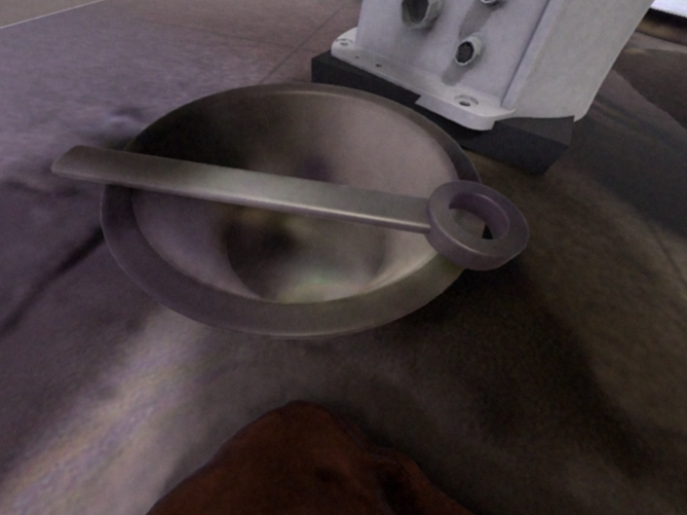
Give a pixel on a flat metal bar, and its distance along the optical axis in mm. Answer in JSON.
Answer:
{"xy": [105, 163], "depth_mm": 77}

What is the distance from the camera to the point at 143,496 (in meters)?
0.074

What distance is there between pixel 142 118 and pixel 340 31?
0.289m

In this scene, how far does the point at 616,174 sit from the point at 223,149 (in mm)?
279

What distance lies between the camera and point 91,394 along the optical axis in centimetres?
8.6

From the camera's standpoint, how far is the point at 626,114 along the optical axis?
0.864 feet

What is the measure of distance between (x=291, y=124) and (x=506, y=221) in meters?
0.116

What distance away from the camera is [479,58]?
6.75 inches

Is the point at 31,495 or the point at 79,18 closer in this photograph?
the point at 31,495

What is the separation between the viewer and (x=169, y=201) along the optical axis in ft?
0.309

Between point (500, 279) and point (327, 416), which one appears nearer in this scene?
point (327, 416)

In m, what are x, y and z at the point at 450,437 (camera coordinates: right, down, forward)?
(0.038, 0.065, 0.092)

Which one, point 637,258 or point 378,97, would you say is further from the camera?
point 637,258

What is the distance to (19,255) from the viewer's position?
4.39 inches

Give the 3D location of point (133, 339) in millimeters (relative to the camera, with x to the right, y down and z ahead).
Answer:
(-85, 33, 98)

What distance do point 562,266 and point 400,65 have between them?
189 millimetres

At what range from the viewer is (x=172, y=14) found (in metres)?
0.319

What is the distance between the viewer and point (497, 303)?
0.412 ft
